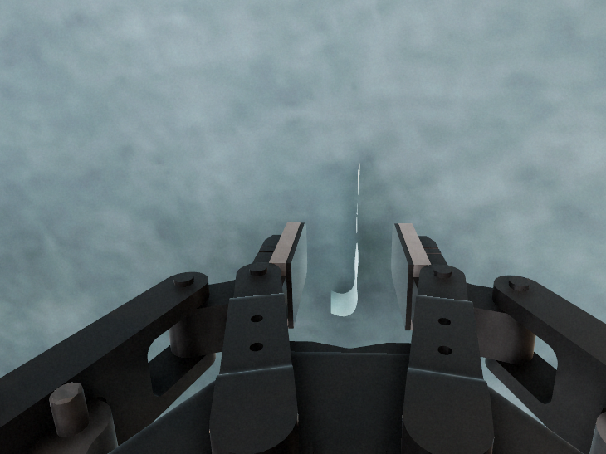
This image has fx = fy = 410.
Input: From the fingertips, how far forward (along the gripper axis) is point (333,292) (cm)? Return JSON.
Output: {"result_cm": 3.5}
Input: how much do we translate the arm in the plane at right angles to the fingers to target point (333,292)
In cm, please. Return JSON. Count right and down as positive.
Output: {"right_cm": -0.7, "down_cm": 3.7}
